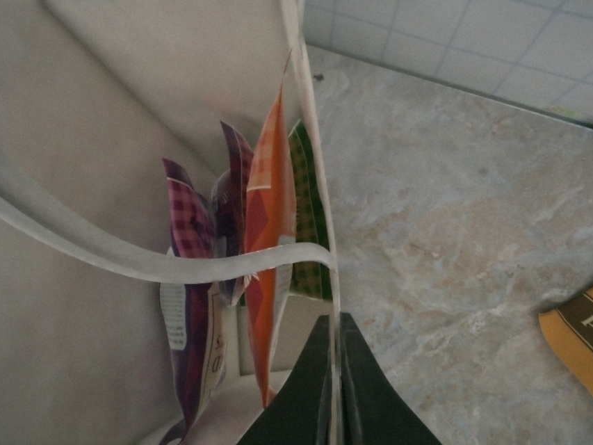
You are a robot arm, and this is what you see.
Input: How far away from the viewer does the purple candy bag at (x=205, y=335) sit?
Output: 174mm
Input: Camera distance of the orange candy bag at (x=265, y=199)?
Output: 133mm
Input: Measure the purple candy bag at (x=205, y=335) to point (x=490, y=179), straight line.
Output: 349mm
Input: Estimate how far from the lens point (x=580, y=36) is.
Output: 284mm
Input: Tell me how far into the scene point (x=406, y=15) sits, measured from the camera.
Output: 343mm
